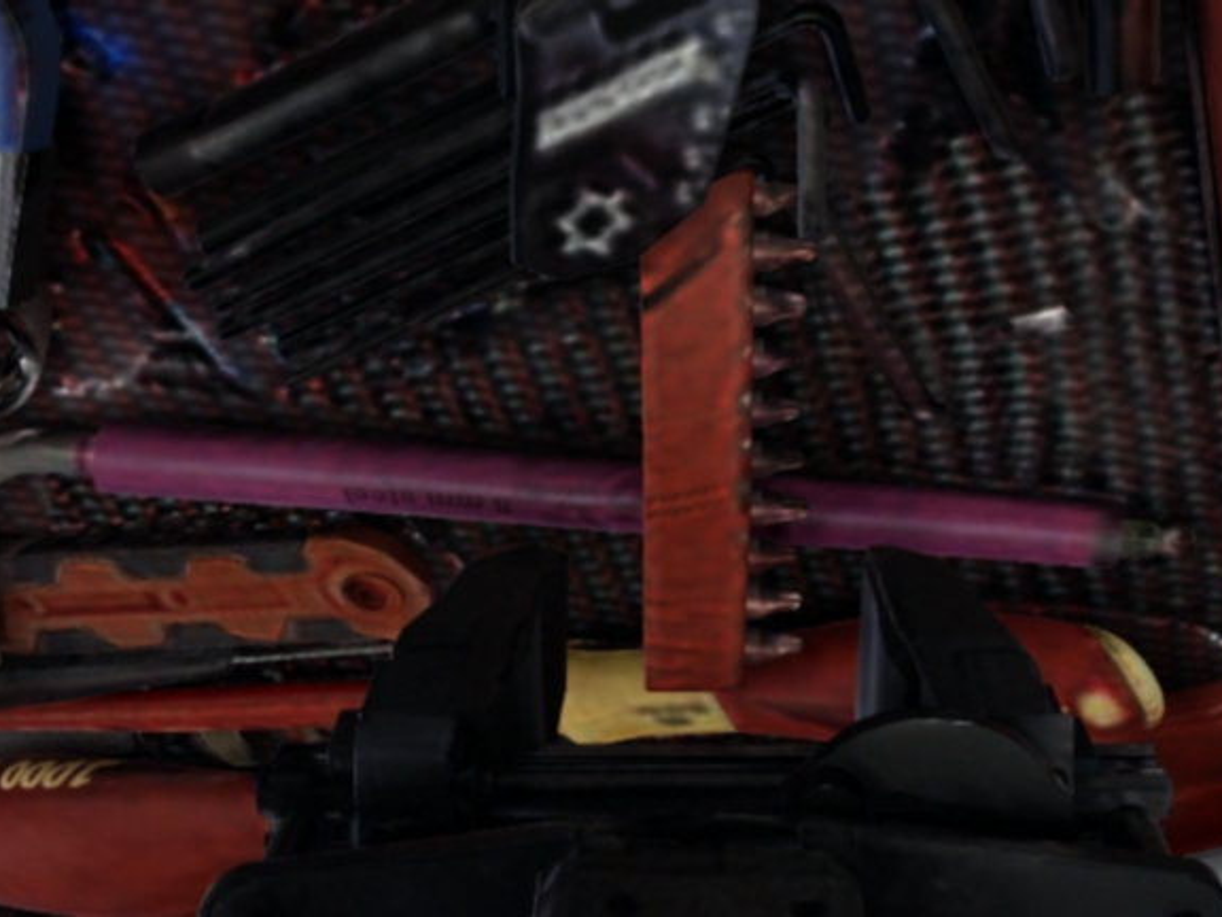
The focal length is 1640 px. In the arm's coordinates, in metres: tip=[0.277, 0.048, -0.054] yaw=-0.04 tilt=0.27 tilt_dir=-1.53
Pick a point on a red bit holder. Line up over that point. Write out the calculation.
Red bit holder: pixel (699, 434)
Where the gripper would land: (706, 478)
Error right in the picture ≈ -0.001 m
Error up in the picture ≈ 0.007 m
Picture right, in the arm's axes = (cos(yaw), sin(yaw)) = (cos(-0.04), sin(-0.04)) = (0.999, -0.040)
Picture up, in the arm's axes = (-sin(yaw), cos(yaw)) = (0.040, 0.999)
Move = error right × picture right + error up × picture up = -0.001 × (0.999, -0.040) + 0.007 × (0.040, 0.999) = (-0.001, 0.007) m
Goal = tip + move = (0.277, 0.048) + (-0.001, 0.007) = (0.276, 0.055) m
Distance to move = √((-0.001)² + 0.007²) = 0.007 m
Lined up already (within 0.02 m)? 0.007 < 0.02, so yes
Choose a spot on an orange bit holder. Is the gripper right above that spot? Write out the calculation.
Orange bit holder: pixel (276, 580)
Where the gripper would land: (706, 478)
Error right in the picture ≈ -0.071 m
Error up in the picture ≈ -0.028 m
Picture right, in the arm's axes = (cos(yaw), sin(yaw)) = (cos(-0.04), sin(-0.04)) = (0.999, -0.040)
Picture up, in the arm's axes = (-sin(yaw), cos(yaw)) = (0.040, 0.999)
Move = error right × picture right + error up × picture up = -0.071 × (0.999, -0.040) + (-0.028) × (0.040, 0.999) = (-0.072, -0.025) m
Goal = tip + move = (0.277, 0.048) + (-0.072, -0.025) = (0.205, 0.023) m
Distance to move = √((-0.072)² + (-0.025)²) = 0.076 m
Lined up (within 0.02 m)? 0.076 ≥ 0.02, so no
